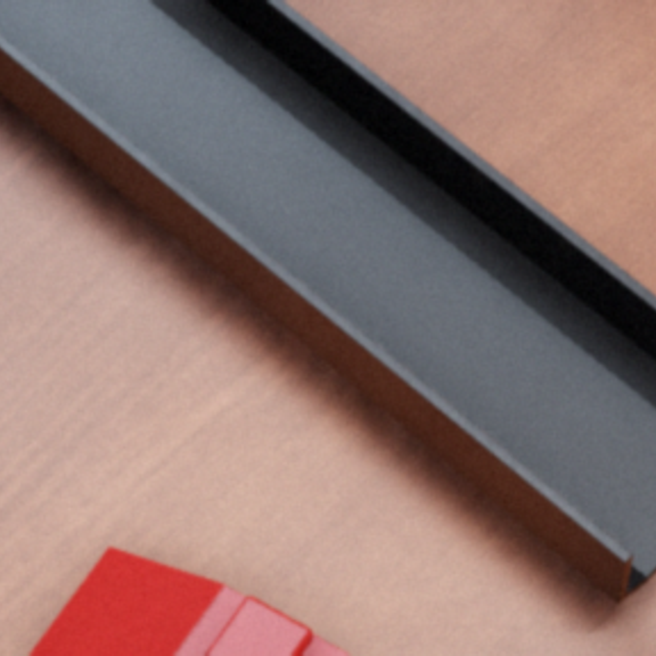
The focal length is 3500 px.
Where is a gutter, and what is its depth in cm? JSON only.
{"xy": [333, 167], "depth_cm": 85.9}
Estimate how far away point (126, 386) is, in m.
0.836
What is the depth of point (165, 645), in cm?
78.1
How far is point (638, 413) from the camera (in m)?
0.831
